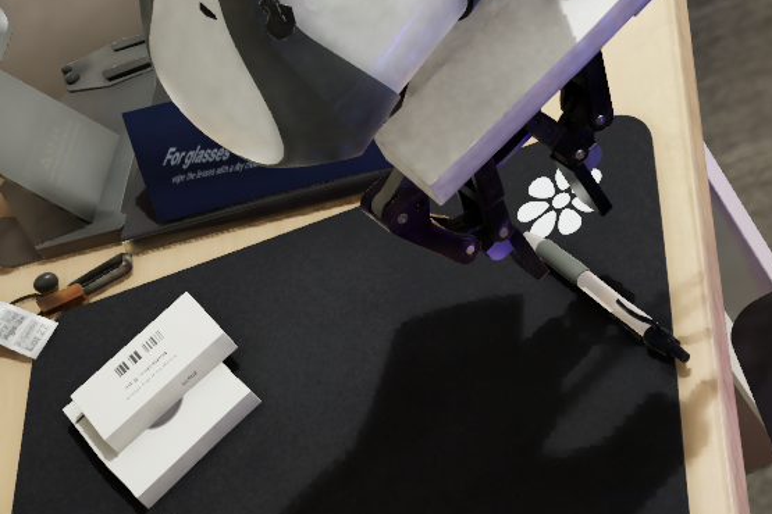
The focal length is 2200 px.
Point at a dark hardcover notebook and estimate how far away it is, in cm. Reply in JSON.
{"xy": [138, 222], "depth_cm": 133.1}
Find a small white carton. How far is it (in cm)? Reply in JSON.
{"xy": [188, 335], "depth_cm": 121.9}
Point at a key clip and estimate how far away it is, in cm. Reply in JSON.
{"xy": [71, 296], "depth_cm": 132.5}
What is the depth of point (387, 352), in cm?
118.2
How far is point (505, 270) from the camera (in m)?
1.181
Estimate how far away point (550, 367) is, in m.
1.124
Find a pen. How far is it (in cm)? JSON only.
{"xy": [669, 346], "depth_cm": 108.5}
